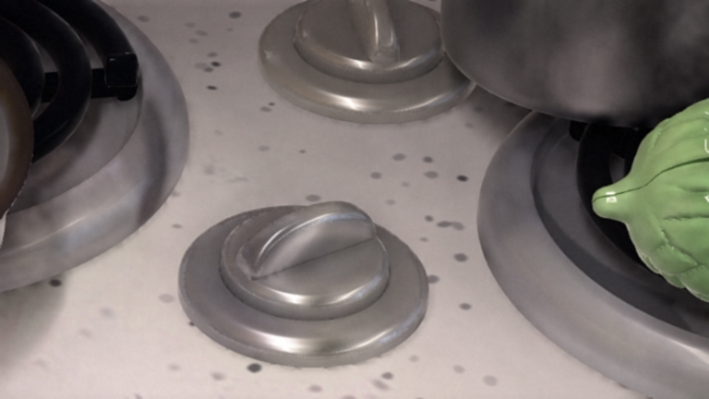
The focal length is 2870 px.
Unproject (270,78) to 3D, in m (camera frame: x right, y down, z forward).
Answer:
(-0.020, -0.028, 0.664)

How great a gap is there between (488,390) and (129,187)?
92 mm

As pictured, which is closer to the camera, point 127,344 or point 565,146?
point 127,344

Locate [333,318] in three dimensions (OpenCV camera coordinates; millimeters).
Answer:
(-4, 24, 585)

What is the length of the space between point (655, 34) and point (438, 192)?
0.06m

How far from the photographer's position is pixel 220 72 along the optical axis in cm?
67.0

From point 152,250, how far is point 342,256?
0.142ft

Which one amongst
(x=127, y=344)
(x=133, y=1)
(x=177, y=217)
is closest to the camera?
(x=127, y=344)

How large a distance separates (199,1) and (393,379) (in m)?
0.15

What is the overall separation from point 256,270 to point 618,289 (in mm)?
78

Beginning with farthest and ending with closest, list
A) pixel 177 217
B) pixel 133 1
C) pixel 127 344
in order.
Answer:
pixel 133 1
pixel 177 217
pixel 127 344

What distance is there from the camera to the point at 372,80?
65.9 cm

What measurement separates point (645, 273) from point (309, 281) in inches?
2.92

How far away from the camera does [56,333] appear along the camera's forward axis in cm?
58.3

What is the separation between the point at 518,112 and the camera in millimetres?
665

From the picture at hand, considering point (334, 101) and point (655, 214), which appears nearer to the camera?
point (655, 214)

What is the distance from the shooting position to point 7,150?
56.7 centimetres

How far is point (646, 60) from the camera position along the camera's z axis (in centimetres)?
60.9

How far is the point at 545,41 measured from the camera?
61.3 cm

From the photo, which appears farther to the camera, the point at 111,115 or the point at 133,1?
the point at 133,1

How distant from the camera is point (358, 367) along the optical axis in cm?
58.1

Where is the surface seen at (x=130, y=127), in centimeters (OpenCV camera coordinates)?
(-5.0, -1.6, 63.9)

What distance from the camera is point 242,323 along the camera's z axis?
1.907 feet
